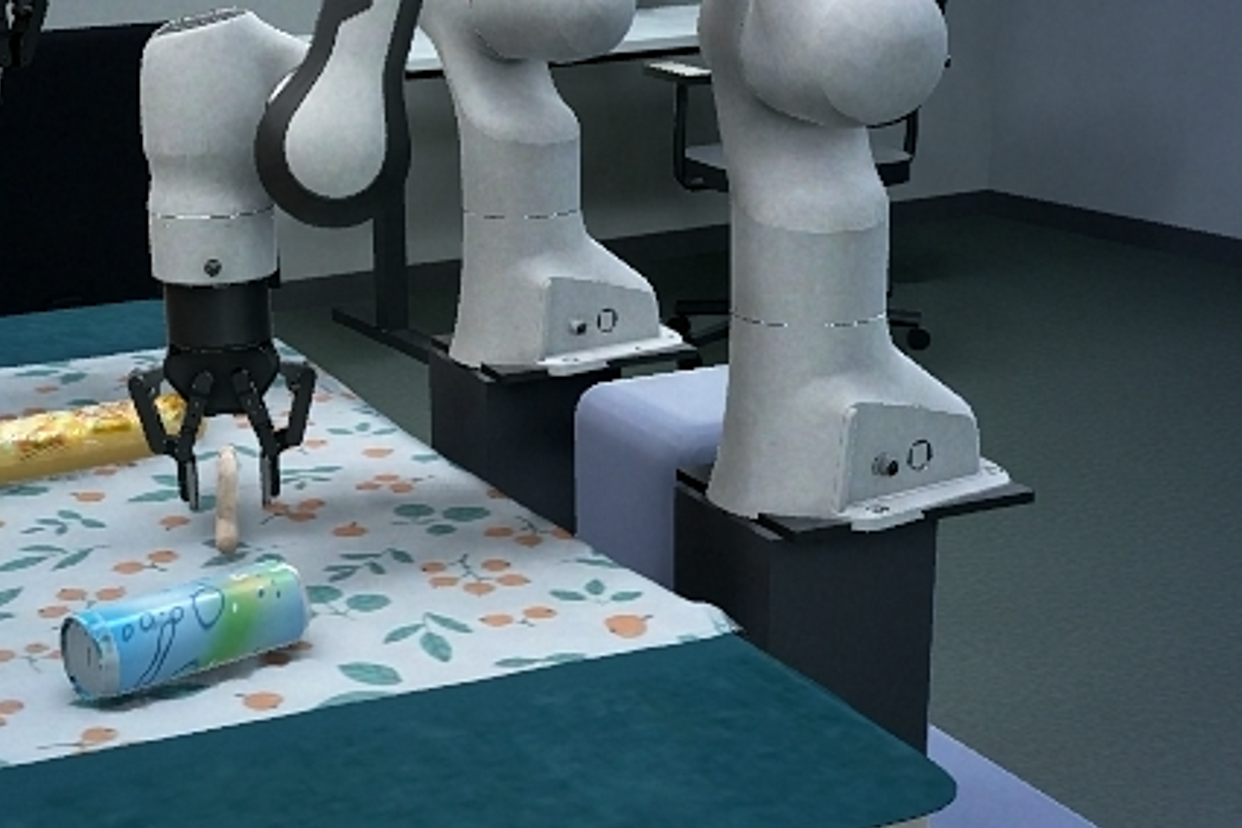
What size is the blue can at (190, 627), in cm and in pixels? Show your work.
Actual size ≈ 15.3 cm
Edge pixels: (64, 662), (308, 596)
Apparent size = √((308 - 64)² + (662 - 596)²) = 253 px
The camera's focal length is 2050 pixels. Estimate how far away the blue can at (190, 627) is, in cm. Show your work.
Depth = focal length · actual size / apparent size = 2050 · 15.3 / 253 = 124.0 cm
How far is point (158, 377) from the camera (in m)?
1.462
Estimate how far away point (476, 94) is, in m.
1.871
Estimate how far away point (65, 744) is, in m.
1.151
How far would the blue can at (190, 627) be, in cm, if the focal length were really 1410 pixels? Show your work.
Depth = focal length · actual size / apparent size = 1410 · 15.3 / 253 = 85.3 cm
